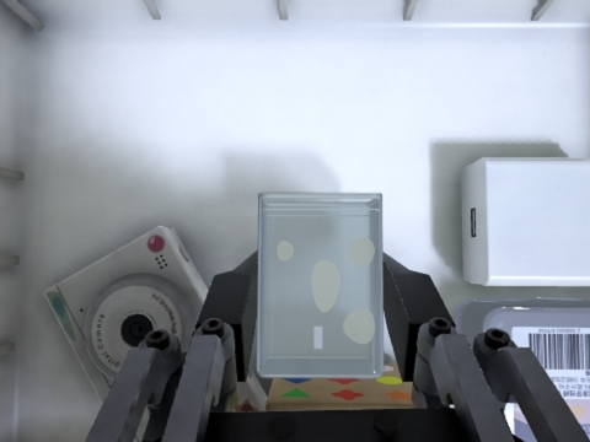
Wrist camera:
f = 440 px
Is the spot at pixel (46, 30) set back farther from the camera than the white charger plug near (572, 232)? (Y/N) Y.
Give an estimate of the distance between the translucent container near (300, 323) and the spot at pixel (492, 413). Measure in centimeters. About 8cm.
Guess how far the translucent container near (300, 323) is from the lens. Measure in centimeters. About 15cm.
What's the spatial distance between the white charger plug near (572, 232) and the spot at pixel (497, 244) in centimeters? About 3cm.
